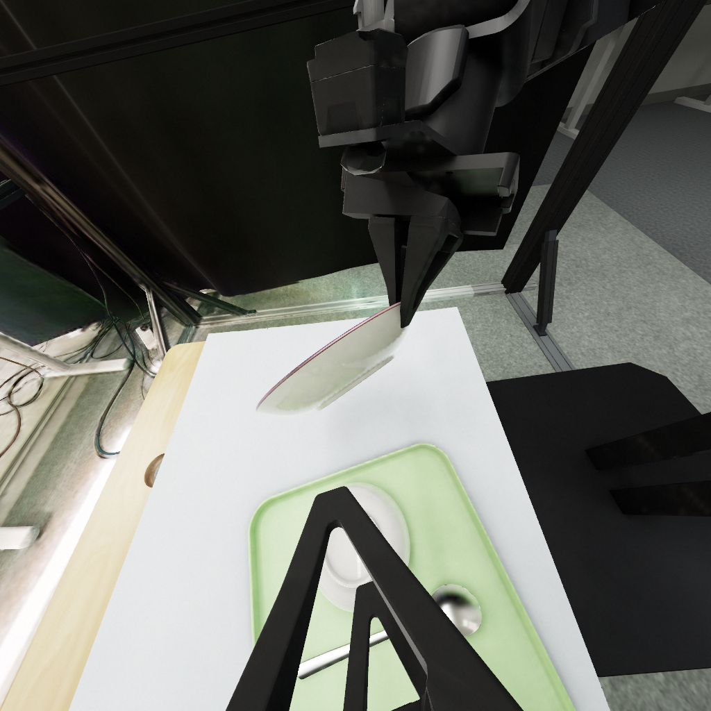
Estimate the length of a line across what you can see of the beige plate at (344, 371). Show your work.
True span ≈ 12.8 cm
Edge pixels: (270, 415), (400, 323)
Span in the image = sqrt((400 - 270)^2 + (415 - 323)^2) = 159 px
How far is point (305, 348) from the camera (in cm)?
44.3
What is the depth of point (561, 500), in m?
0.58
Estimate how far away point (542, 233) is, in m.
1.01
